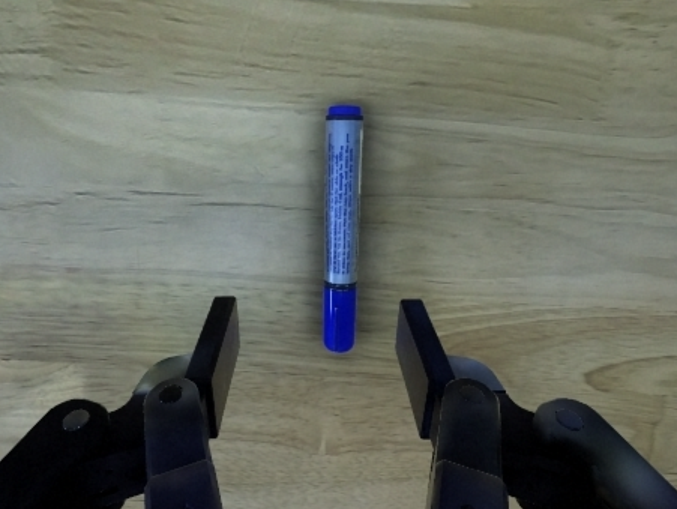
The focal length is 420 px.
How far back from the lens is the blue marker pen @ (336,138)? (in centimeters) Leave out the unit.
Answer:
20.0
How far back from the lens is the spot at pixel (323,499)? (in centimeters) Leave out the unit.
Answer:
27.2
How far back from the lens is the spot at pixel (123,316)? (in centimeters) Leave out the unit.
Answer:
23.5
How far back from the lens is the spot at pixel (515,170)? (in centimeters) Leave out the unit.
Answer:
22.9
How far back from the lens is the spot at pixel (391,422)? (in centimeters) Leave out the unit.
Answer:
26.2
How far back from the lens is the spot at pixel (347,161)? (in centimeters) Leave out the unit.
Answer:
20.3
